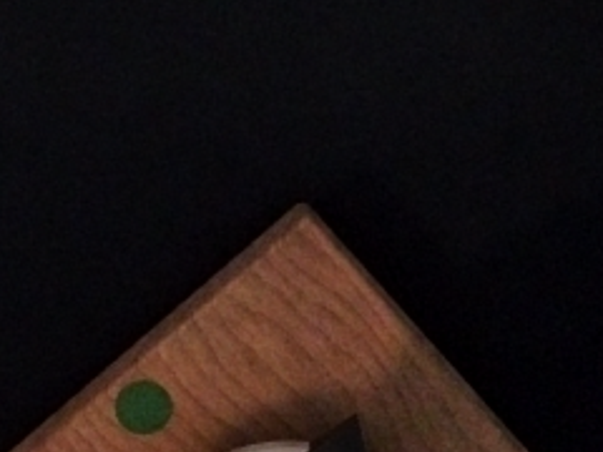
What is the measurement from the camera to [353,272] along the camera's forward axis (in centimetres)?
28.8

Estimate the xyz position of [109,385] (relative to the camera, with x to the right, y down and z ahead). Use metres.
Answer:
(-0.043, 0.035, 0.291)

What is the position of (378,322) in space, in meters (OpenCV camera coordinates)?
(0.017, 0.021, 0.291)

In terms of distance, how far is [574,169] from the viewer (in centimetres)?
30.6

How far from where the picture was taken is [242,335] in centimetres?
28.9

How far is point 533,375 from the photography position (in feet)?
1.038

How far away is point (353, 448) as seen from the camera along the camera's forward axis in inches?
11.00

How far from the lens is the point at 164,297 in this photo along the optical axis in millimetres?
305

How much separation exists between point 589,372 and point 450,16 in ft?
0.295

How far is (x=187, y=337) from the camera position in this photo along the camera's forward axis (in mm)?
289

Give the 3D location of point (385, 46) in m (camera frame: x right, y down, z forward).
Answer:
(0.018, -0.039, 0.297)

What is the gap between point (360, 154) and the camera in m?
0.302

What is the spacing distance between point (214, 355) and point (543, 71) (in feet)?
0.314

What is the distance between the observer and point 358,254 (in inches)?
12.07
